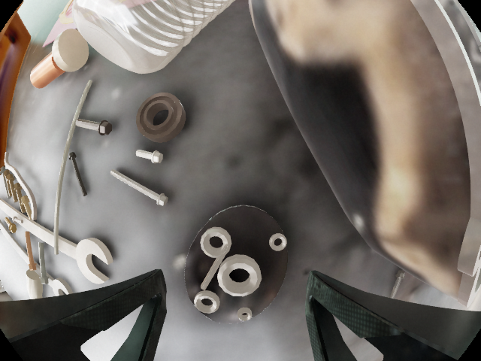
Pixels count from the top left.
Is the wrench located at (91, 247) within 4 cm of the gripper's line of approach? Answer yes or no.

No

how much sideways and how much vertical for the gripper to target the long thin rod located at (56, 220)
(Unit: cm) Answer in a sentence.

Shift it 13.0 cm to the left and 1.6 cm up.

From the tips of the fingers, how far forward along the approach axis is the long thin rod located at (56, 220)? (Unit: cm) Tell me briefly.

Still 1.8 cm.

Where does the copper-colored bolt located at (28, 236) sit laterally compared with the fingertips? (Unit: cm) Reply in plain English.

19.0 cm to the left to line up with the copper-colored bolt located at (28, 236).

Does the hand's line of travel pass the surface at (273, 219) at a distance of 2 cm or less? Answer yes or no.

No

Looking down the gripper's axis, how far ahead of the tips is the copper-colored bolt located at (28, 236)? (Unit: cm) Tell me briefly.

1.4 cm more.

